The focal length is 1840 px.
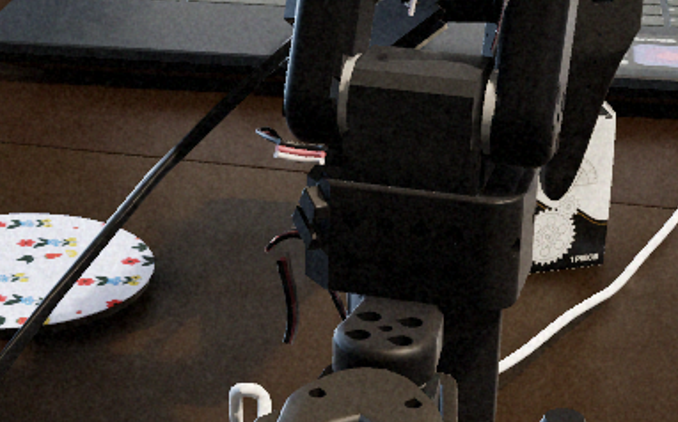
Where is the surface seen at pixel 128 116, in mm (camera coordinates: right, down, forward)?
(-94, -42, 822)

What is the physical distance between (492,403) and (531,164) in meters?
0.075

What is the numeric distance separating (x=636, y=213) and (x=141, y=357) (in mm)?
228

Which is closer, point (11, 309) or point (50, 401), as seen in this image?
point (50, 401)

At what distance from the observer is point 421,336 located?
1.370ft

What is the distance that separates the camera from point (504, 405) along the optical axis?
0.573m

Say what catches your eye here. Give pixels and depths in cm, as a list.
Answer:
- white cable (625,275): 66.3 cm

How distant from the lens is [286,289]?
0.460 metres

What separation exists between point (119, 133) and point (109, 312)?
190 millimetres

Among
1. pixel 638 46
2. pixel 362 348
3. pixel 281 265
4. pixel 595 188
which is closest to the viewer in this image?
pixel 362 348

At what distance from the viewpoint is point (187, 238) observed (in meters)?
0.692

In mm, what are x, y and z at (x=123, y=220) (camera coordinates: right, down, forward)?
(-53, 2, 451)

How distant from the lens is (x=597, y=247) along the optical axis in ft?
2.208

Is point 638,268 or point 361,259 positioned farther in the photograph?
point 638,268

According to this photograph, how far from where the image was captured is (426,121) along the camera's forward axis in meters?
0.419

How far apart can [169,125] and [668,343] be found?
28.2cm

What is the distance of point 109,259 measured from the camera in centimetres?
65.8

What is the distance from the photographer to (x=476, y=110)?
0.420 meters
